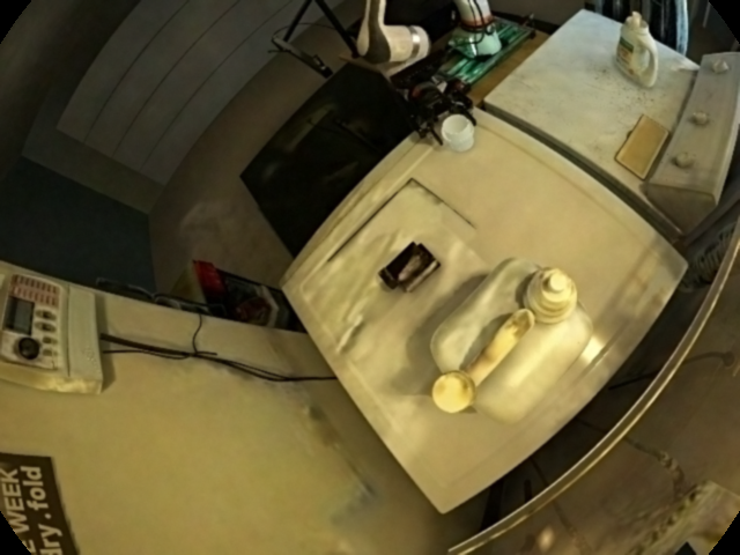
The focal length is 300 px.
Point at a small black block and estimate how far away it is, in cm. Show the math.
Position in the image: (407, 275)
Endpoints: (389, 287), (428, 251)
Size in the image = sqrt((428 - 389)^2 + (287 - 251)^2) = 53 px
True size: about 10.4 cm
Depth = focal length * true size / size in the image = 300 * 10.4 / 53 = 58.9 cm
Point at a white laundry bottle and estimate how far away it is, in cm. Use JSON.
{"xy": [635, 61], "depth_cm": 45.4}
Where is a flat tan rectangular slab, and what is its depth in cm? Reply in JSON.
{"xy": [638, 145], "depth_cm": 48.8}
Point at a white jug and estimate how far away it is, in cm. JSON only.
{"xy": [515, 350], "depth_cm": 31.1}
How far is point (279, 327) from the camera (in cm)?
167.4
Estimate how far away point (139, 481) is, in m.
0.23
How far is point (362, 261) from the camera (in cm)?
66.8
